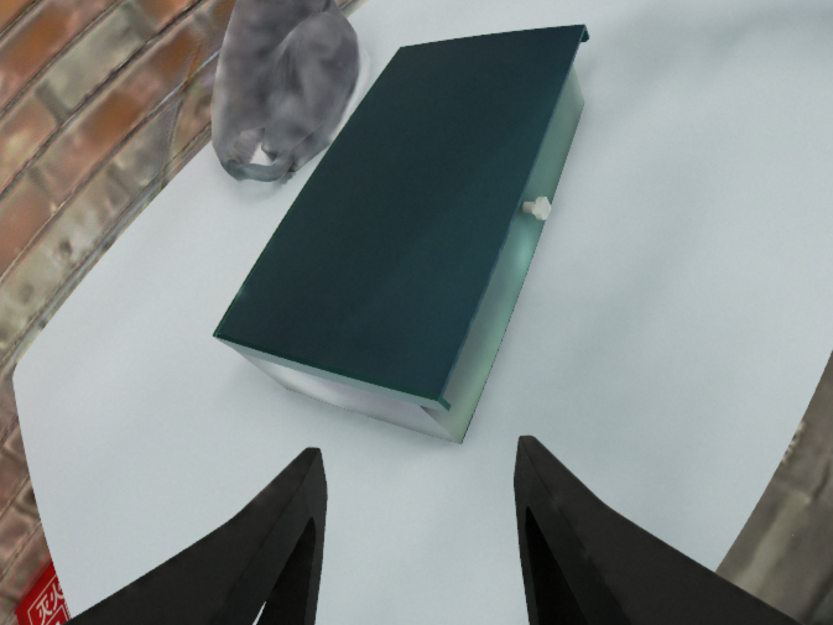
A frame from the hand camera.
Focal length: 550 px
Would the tool's pointing direction hit within 5 cm of the spot at (480, 201)?
(1) Yes (2) No
=> (1) Yes
What planar nudge makes the fingers point straight at the dark green box @ (423, 202) (centimetres)?
=> right: 0.1 cm, up: 0.3 cm
What is the Euclidean distance from the gripper fingertips to the grey baseball cap?
(1) 61.6 cm (2) 39.4 cm
=> (2) 39.4 cm
How far are the pincers' tips from the spot at (551, 78)?
(1) 23.5 cm (2) 49.0 cm
=> (1) 23.5 cm
Lateral shift needed to align the end effector with the spot at (359, 307)?
(1) left: 2.7 cm (2) right: 2.7 cm
=> (1) left: 2.7 cm
From the fingertips, how far forward (along the gripper axis) is the dark green box @ (423, 202)?
(1) 16.9 cm (2) 32.6 cm (3) 8.8 cm (4) 62.8 cm
=> (1) 16.9 cm
